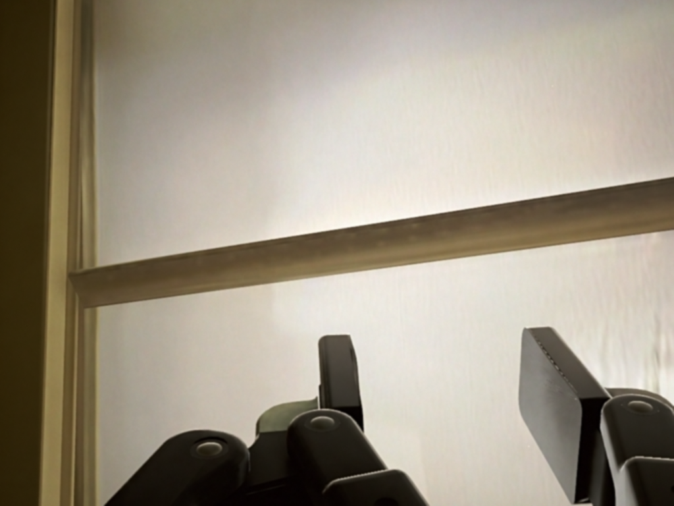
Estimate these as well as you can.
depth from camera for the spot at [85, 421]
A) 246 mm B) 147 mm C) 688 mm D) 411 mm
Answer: D)
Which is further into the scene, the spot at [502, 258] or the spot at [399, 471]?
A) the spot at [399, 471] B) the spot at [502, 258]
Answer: B)
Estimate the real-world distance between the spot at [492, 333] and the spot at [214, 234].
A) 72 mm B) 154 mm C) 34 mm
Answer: B)
